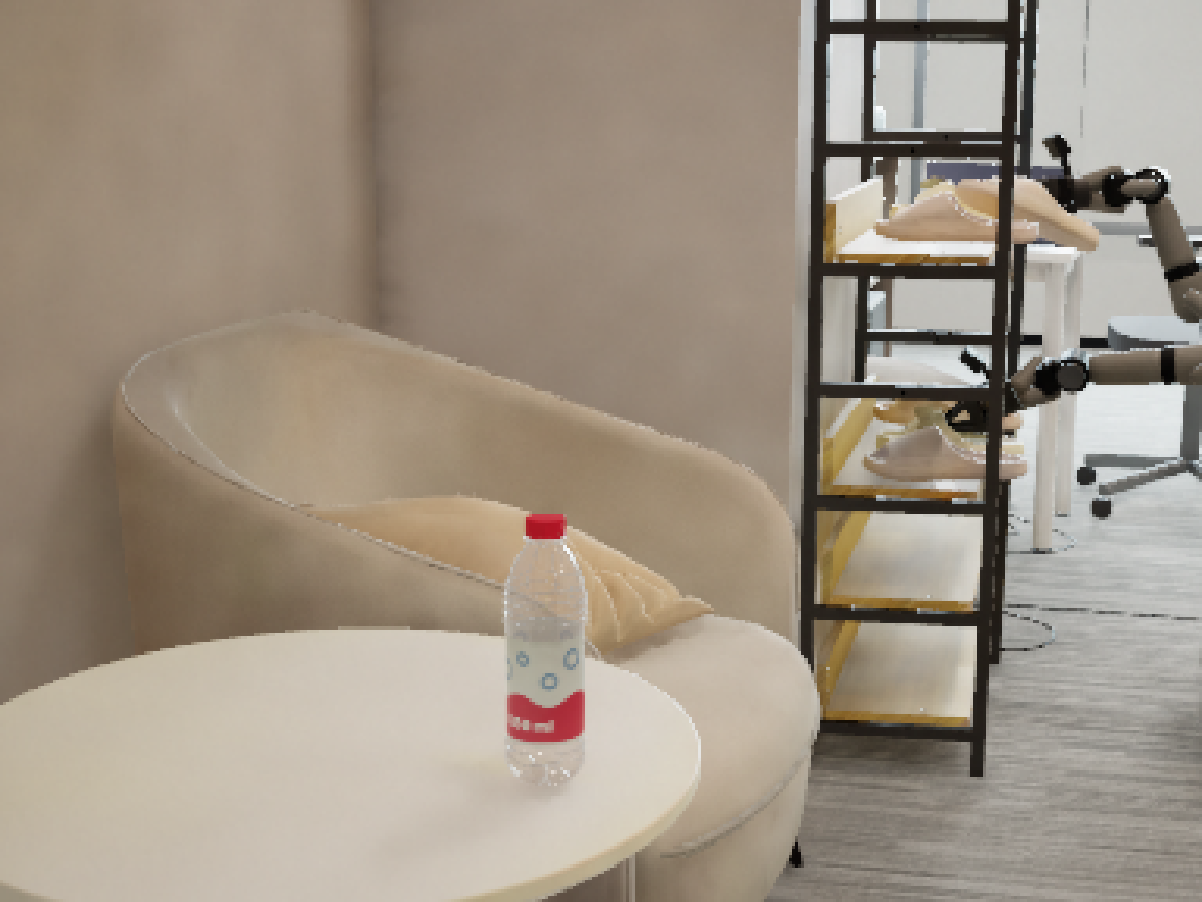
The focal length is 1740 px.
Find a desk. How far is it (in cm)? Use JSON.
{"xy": [1053, 411], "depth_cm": 414.9}
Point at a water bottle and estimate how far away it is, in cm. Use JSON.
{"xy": [533, 734], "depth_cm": 133.1}
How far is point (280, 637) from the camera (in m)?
1.666
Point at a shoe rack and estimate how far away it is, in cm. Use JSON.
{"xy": [912, 656], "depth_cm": 314.7}
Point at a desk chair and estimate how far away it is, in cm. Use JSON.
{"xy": [1191, 436], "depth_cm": 466.8}
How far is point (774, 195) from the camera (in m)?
2.619
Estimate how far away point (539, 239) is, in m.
2.688
